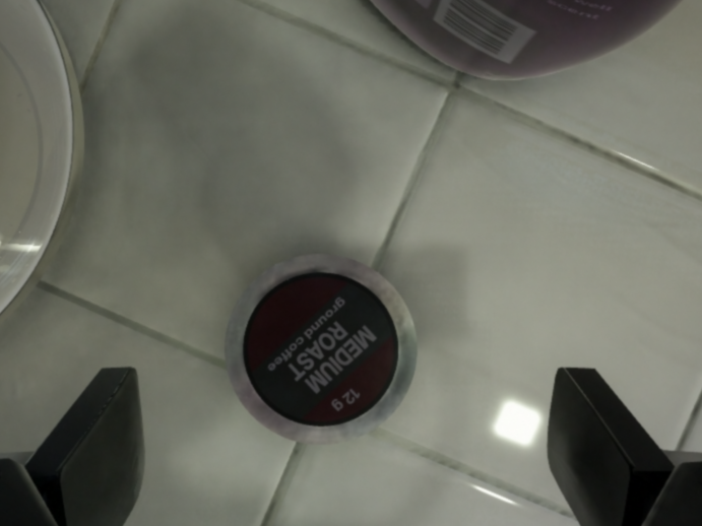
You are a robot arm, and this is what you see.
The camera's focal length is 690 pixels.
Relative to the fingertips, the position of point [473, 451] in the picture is lower.
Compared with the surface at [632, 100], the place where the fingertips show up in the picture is lower.
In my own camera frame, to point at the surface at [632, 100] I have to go up.
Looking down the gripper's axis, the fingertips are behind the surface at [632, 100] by 9.7 centimetres.
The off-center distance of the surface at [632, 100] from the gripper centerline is 9.2 centimetres to the right.
